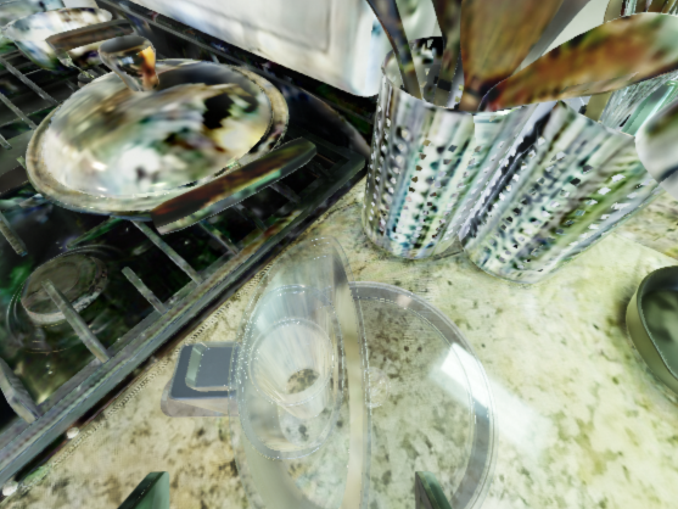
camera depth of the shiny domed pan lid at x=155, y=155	248 millimetres
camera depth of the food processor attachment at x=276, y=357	172 millimetres
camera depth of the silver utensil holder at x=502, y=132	203 millimetres
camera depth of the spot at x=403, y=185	253 millimetres
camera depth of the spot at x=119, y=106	265 millimetres
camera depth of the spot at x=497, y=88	201 millimetres
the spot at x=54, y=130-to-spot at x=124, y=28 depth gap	92 millimetres
